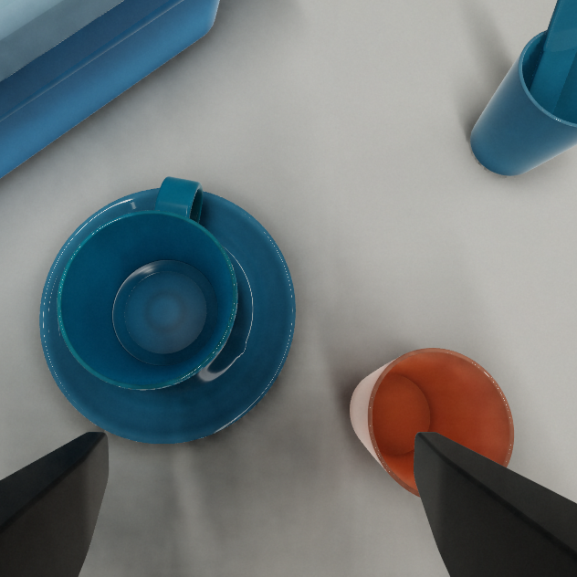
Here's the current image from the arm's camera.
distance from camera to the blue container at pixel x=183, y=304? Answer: 201mm
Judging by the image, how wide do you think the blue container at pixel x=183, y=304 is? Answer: 58mm
